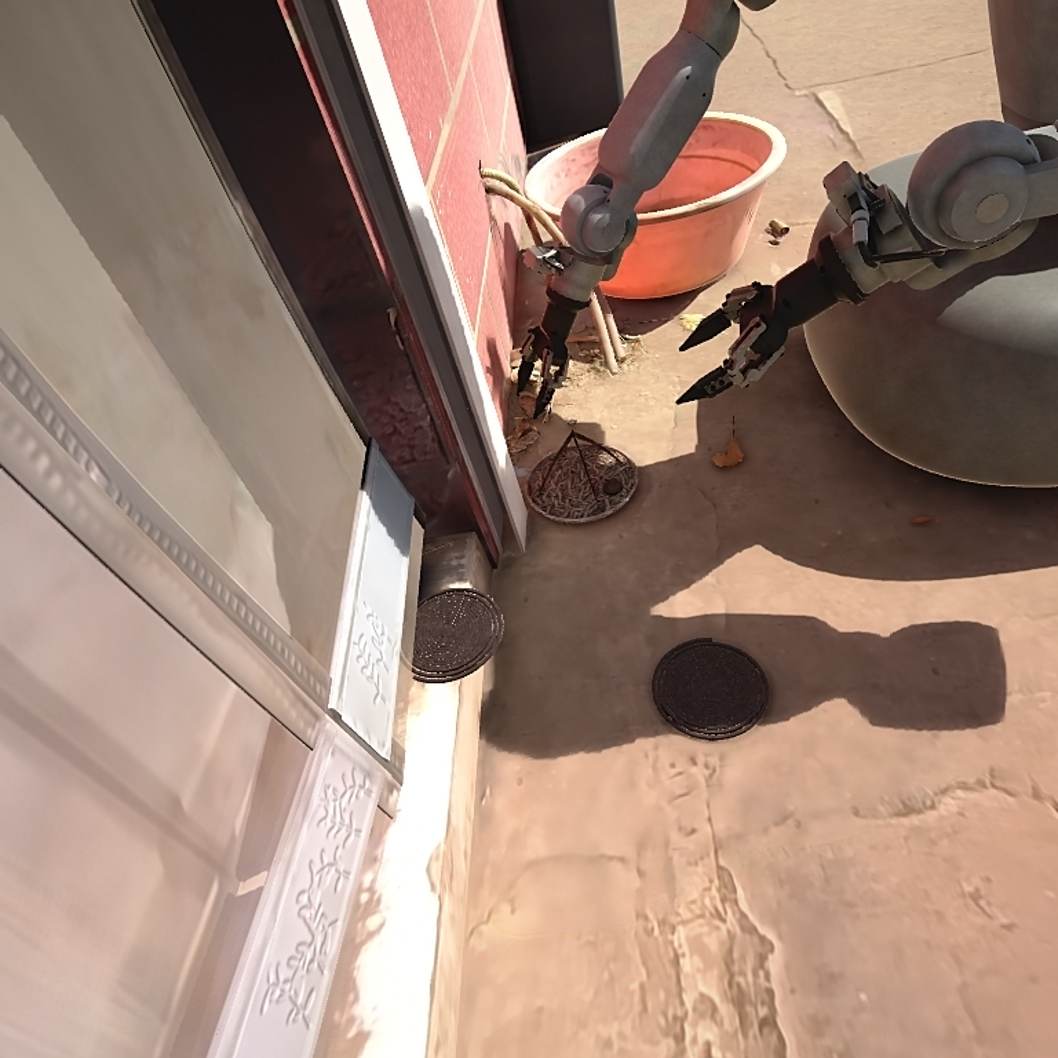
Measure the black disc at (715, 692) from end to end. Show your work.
Actual size ≈ 12.3 cm
Endpoints: (654, 670), (765, 710)
Size in pixels = √((765 − 654)² + (710 − 670)²) = 118 px
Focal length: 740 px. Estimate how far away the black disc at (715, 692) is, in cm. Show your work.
Depth = focal length × actual size ÷ size in pixels = 740 × 12.3 ÷ 118 = 77.1 cm
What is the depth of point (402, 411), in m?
0.797
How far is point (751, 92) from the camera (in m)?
2.022
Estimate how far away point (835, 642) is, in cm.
81.1
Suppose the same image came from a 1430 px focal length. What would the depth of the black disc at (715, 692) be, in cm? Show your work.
Depth = focal length × actual size ÷ size in pixels = 1430 × 12.3 ÷ 118 = 149.1 cm
